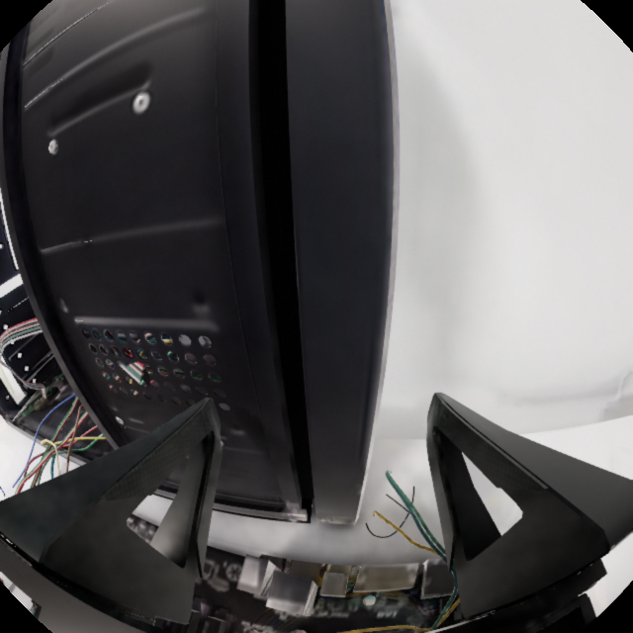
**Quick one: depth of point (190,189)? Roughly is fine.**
7 centimetres

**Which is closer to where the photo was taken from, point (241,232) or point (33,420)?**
point (241,232)

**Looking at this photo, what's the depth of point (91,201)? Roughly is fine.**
7 centimetres

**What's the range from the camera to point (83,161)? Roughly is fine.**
6 centimetres

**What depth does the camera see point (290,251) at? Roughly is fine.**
9 centimetres

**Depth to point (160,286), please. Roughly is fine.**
8 centimetres

